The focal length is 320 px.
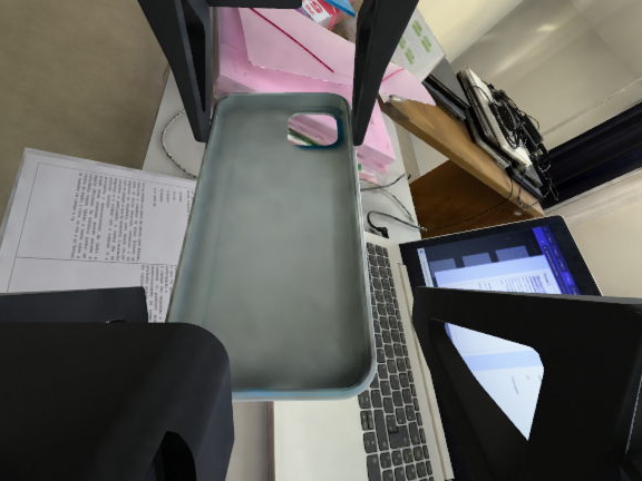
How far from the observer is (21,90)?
0.962 m

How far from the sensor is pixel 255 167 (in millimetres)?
169

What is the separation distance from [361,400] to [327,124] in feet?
1.258

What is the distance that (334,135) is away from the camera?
1.673 feet

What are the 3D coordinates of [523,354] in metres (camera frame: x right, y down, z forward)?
(0.277, 0.157, 0.465)

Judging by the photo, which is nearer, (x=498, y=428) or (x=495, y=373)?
(x=498, y=428)

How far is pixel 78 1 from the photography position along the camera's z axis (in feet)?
4.056

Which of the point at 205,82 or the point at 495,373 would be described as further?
the point at 495,373

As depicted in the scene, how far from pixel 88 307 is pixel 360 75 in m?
0.159

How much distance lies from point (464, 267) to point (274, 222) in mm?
458

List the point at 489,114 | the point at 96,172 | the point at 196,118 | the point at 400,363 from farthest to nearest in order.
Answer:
the point at 489,114, the point at 400,363, the point at 96,172, the point at 196,118

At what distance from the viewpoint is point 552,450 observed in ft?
0.198

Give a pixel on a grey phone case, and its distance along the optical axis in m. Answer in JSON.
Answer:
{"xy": [311, 283], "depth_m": 0.138}

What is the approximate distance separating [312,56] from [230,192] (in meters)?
0.380

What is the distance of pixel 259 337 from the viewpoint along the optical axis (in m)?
0.125

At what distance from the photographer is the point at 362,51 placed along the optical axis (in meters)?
0.172

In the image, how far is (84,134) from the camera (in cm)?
103.6

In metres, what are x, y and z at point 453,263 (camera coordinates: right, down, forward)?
(0.212, 0.037, 0.540)
